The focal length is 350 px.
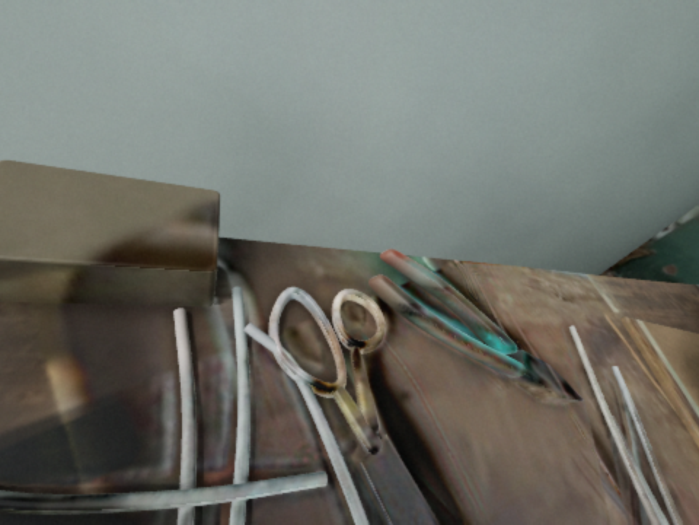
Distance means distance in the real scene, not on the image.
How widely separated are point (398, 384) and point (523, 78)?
105.2cm

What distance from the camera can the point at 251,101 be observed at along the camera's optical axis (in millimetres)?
886

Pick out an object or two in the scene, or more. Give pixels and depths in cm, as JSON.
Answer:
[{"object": "olive-brown box", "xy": [172, 253], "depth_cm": 19.8}, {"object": "scissors", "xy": [405, 505], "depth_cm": 18.7}, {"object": "green handled pliers", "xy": [513, 366], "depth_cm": 26.4}, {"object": "thin whitish tube", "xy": [243, 359], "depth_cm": 20.6}, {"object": "thin pale rod", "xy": [635, 480], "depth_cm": 24.0}]

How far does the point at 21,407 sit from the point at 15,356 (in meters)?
0.027

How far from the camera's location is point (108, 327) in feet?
0.645

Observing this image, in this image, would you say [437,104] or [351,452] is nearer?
[351,452]

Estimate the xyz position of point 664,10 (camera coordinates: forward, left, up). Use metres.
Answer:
(0.894, -0.822, 0.655)

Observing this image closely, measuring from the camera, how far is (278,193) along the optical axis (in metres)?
1.133

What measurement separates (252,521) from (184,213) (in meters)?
0.172

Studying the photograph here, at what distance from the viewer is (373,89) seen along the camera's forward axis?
3.016ft

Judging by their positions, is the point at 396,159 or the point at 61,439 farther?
the point at 396,159

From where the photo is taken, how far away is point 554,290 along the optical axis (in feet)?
1.242

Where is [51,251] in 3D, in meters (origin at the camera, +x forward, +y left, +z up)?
(0.174, 0.148, 0.006)

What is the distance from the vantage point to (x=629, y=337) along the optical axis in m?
0.374

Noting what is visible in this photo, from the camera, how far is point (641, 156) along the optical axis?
1310mm

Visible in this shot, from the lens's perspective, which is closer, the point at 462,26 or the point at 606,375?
the point at 606,375

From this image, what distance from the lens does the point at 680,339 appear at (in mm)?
399

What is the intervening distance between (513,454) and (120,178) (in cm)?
31.4
